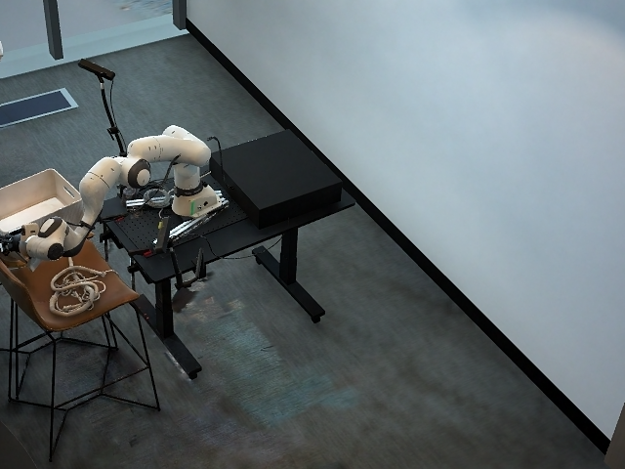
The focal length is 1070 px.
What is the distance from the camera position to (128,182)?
13.990 ft

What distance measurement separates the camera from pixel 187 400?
4.93m

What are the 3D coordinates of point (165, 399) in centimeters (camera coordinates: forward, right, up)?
(492.9, -68.0, -76.2)

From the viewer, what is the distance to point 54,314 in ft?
14.10

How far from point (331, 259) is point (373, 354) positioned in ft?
2.35

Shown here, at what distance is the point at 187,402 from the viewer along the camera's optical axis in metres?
4.92

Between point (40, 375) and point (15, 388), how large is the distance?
0.13 meters

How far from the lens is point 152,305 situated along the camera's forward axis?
5273 millimetres

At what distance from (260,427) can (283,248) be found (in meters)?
0.95

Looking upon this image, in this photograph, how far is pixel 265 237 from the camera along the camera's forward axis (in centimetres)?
470.8

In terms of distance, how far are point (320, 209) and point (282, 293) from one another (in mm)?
782

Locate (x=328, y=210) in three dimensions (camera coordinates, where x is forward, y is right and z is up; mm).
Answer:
(4880, 74, 110)

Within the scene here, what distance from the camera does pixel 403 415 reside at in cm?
492.6

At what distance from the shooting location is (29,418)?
4.80 metres

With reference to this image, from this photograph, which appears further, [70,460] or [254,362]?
[254,362]

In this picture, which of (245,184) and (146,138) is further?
(245,184)

